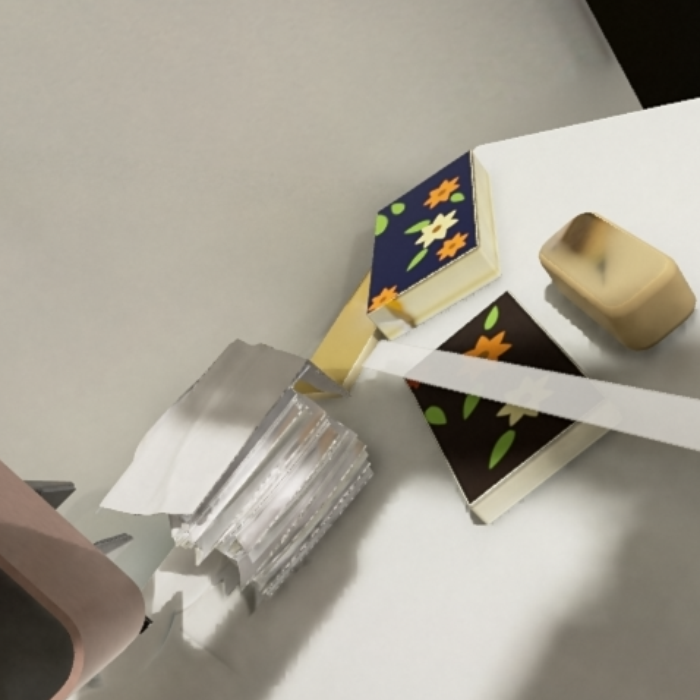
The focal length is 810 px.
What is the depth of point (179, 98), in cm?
61.7
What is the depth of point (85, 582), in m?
0.349
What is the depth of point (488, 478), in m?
0.421
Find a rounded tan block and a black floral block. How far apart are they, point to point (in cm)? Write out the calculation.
Rounded tan block: at (615, 281), depth ≈ 43.2 cm
Black floral block: at (485, 445), depth ≈ 43.9 cm
Gap across the image ≈ 11.1 cm
Depth gap = 43.9 - 43.2 = 0.7 cm
Total distance = sqrt(gap across the image^2 + depth gap^2) = sqrt(11.1^2 + 0.7^2) = 11.1 cm
